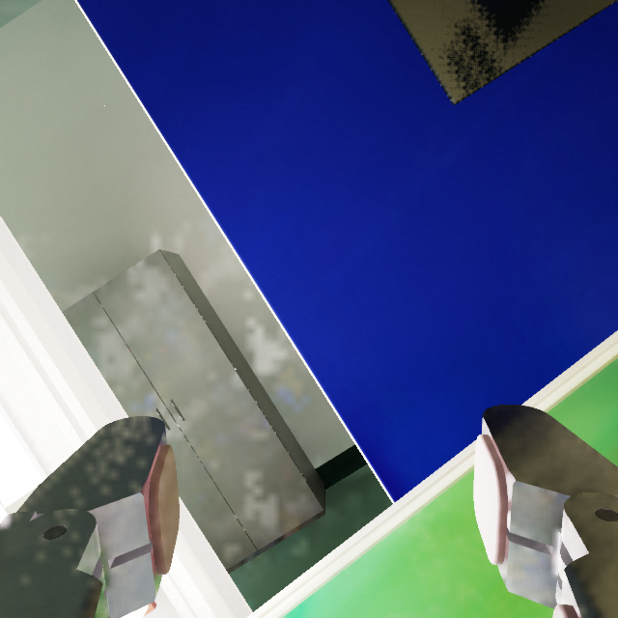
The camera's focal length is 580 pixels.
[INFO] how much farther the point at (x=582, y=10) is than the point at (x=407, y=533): 11.5 cm
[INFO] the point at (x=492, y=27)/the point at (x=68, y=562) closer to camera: the point at (x=68, y=562)
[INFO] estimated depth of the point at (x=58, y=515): 13.3 cm
